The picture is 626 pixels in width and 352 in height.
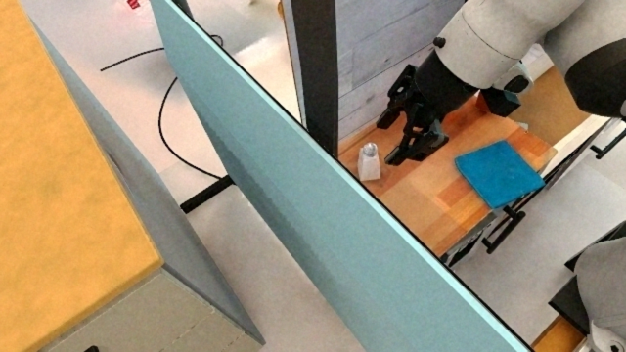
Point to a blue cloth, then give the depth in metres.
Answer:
(500, 171), 0.610 metres

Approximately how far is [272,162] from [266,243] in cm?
60.7

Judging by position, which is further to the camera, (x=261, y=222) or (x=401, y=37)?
(x=261, y=222)

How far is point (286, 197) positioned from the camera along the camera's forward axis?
0.623 meters

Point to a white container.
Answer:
(366, 161)

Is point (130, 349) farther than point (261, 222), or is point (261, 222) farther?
point (261, 222)

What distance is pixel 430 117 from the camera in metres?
0.468

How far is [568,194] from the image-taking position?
3.785 ft

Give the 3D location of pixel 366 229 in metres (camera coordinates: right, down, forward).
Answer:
(0.064, 0.064, 0.439)

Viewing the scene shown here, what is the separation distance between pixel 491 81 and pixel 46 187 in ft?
1.863

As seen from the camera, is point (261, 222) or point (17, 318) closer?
point (17, 318)

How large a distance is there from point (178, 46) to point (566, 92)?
0.830 metres

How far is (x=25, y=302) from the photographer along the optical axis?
0.400 meters

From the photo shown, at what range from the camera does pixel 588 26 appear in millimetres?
359

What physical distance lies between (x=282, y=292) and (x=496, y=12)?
0.903 meters

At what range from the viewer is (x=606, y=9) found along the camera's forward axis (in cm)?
35.1

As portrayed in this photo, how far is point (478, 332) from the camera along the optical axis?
351mm

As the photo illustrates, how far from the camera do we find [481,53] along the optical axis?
15.33 inches

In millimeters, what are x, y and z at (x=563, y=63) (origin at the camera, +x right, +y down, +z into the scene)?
(264, -119, 387)
